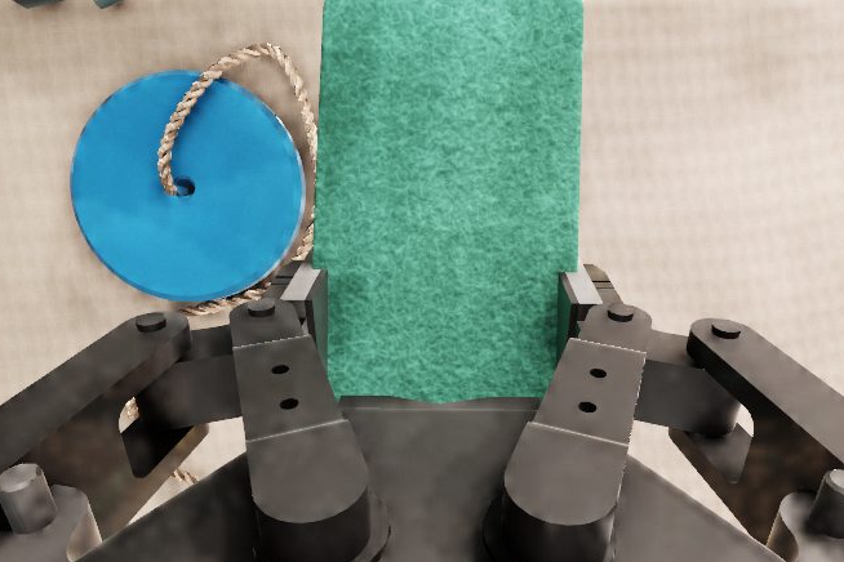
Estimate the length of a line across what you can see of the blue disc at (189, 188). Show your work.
True span ≈ 10.6 cm
Opposite edges: (102, 102), (272, 271)
Apparent span = √((272 - 102)² + (271 - 102)²) = 240 px
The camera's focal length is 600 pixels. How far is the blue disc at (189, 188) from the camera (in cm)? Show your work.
Depth = focal length × true span / apparent span = 600 × 10.6 / 240 = 26.5 cm
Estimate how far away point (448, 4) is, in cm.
13.1
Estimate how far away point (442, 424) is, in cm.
8.6
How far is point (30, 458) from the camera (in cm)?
7.8
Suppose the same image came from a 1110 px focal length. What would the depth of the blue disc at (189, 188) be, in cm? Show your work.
Depth = focal length × true span / apparent span = 1110 × 10.6 / 240 = 49.0 cm
